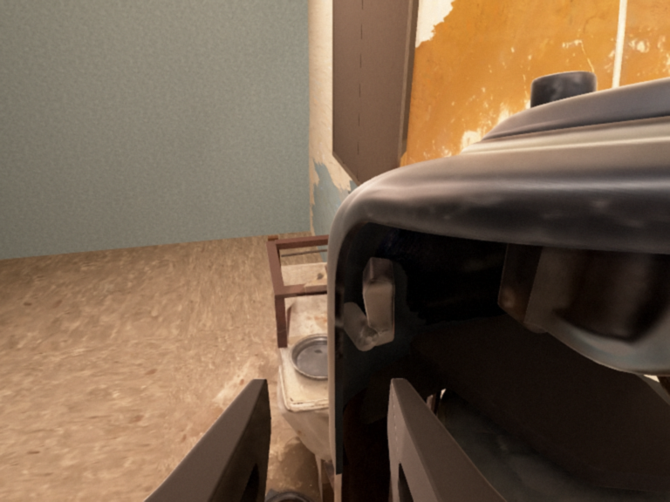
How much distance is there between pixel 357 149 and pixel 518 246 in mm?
1590

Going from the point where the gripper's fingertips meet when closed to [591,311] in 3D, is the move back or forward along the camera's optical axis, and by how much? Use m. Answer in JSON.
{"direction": "back", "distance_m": 0.043}

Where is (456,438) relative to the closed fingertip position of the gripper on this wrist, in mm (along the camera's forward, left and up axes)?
(29, -35, -21)

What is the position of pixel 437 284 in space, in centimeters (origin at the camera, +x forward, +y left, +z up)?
(13.7, -3.3, -1.1)

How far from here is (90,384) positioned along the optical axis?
1.72 meters

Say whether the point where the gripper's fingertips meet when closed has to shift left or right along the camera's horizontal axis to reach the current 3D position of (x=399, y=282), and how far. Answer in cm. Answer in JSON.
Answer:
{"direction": "right", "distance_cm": 2.1}

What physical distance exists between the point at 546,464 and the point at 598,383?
29 millimetres

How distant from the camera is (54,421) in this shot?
1.56m

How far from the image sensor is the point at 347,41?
159.9cm

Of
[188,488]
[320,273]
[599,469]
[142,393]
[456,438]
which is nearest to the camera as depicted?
[188,488]

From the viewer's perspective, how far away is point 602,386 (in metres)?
0.12

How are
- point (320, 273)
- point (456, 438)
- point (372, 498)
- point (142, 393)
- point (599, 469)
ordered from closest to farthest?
point (599, 469) < point (456, 438) < point (372, 498) < point (320, 273) < point (142, 393)

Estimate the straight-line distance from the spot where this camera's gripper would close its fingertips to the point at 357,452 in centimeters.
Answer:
7.8

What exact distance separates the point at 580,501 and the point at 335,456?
59 millimetres

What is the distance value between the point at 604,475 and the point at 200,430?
1.64 meters

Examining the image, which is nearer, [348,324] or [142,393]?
[348,324]

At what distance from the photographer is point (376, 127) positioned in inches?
54.03

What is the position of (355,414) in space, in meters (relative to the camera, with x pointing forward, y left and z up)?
(0.143, -0.007, -0.055)

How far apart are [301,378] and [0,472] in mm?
1115

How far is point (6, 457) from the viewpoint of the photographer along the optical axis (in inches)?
56.06

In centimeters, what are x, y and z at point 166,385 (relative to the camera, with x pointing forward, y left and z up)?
(171.3, 68.2, -54.5)

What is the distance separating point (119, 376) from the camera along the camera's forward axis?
5.768ft

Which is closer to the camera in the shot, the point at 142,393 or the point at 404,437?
the point at 404,437

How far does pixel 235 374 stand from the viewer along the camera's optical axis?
1.77m

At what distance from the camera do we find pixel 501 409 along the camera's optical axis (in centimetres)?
11.2

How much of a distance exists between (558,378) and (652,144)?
105mm

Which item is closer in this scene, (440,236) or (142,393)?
(440,236)
